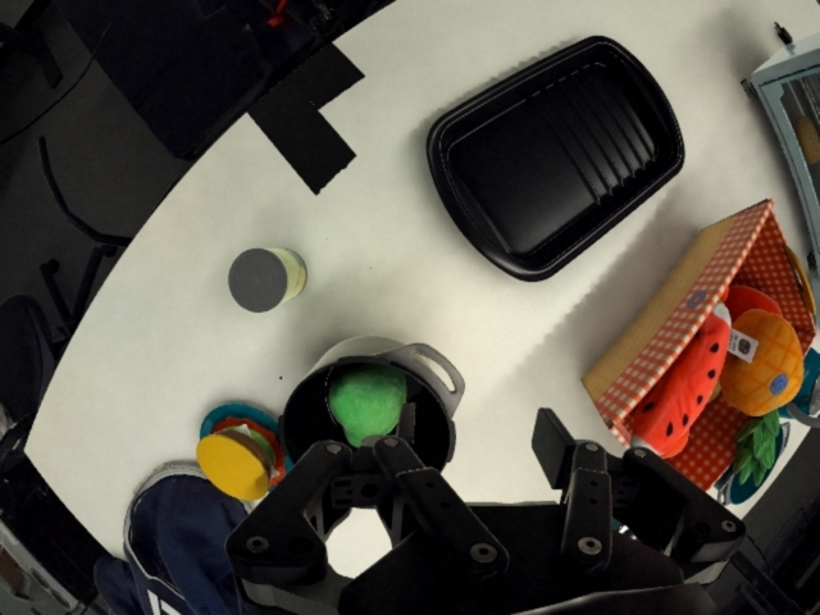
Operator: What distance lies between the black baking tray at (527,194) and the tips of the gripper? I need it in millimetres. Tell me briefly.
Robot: Estimated at 206 mm.
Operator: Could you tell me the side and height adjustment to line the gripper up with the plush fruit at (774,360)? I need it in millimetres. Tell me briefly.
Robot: Shift it 255 mm right and 8 mm up.
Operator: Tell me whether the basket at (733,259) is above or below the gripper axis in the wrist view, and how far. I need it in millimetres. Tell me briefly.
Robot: Estimate: 83 mm up.
